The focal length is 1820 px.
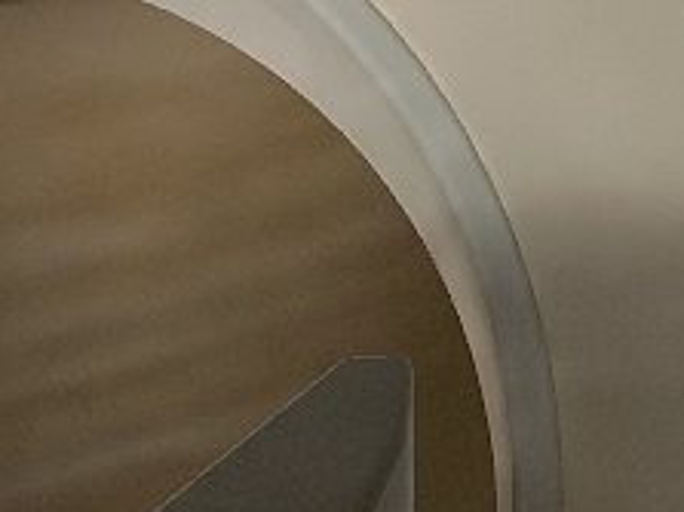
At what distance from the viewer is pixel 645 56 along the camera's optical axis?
0.103 m

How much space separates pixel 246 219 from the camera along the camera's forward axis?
17.0cm

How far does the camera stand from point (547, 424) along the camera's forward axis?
0.326 ft

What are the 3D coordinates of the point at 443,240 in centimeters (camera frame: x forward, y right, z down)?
(11.4, 0.6, -0.1)

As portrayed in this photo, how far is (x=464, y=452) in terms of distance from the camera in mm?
165

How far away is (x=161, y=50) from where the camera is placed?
17.4cm

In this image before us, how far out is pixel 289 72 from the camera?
12.6 centimetres

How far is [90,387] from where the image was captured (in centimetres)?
16.8

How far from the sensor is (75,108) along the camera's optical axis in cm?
17.3

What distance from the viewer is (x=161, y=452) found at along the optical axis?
0.545 feet

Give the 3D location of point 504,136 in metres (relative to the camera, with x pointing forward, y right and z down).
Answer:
(0.103, 0.009, -0.007)

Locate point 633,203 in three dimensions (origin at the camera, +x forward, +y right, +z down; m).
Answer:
(0.102, 0.016, -0.003)
